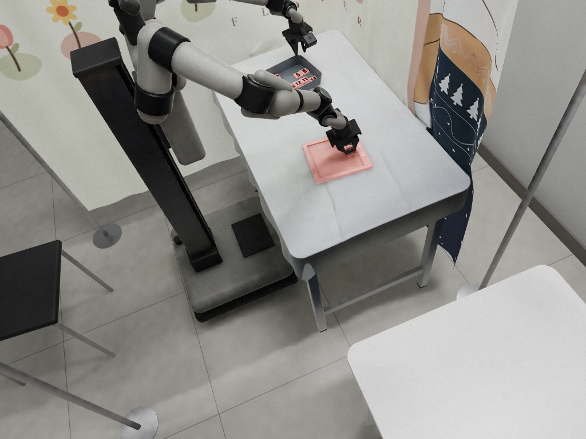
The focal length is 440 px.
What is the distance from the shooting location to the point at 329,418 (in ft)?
5.55

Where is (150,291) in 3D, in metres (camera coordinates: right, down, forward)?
(-0.697, 0.353, 2.125)

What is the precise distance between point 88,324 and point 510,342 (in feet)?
5.96

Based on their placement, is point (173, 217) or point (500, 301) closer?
point (500, 301)

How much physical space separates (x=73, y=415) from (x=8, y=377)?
0.32 metres

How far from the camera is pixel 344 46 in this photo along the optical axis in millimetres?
1822

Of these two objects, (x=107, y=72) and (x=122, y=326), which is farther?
(x=122, y=326)

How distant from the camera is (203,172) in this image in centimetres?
253.7

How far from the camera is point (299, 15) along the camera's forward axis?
1.56m

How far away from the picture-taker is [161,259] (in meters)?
2.23

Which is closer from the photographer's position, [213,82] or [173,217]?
[213,82]

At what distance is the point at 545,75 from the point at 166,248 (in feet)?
6.17

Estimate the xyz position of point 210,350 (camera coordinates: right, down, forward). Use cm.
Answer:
(-36.1, 57.5, 191.4)

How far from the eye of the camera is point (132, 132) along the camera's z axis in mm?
1298

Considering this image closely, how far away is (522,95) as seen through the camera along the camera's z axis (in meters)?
1.88

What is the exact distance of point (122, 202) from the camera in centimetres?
248.7

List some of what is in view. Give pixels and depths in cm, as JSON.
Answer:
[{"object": "dark grey tray", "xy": [282, 68], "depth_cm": 176.4}, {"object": "pink puzzle board", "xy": [331, 168], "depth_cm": 143.8}]

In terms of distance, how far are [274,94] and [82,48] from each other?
1.838 feet
